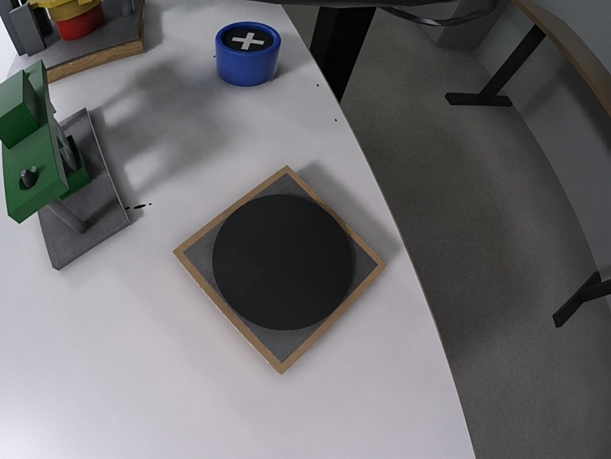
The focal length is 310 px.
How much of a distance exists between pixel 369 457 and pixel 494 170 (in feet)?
5.190

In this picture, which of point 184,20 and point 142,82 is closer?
point 142,82

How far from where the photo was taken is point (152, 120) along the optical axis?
237 millimetres

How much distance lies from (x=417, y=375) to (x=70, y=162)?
0.296m

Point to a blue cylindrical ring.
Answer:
(256, 46)

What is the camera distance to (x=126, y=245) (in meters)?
0.195

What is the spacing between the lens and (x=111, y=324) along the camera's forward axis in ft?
0.568

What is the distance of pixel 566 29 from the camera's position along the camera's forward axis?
93.7 cm

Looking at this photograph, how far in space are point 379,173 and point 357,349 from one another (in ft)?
3.513

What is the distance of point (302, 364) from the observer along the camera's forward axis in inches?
7.47

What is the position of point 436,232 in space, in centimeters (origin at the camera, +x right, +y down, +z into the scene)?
(51.8, 1.3, 114.0)

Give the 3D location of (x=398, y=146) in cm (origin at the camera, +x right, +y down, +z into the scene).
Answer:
(40.6, -36.4, 127.0)

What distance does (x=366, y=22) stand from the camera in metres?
0.371

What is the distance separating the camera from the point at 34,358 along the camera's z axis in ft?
0.484

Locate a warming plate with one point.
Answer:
[265,282]

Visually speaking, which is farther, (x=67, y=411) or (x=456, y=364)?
(x=456, y=364)

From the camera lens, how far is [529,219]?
51.17 inches

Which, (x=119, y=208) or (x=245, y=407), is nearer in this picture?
(x=245, y=407)

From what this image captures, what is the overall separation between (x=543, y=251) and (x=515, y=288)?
0.341 m
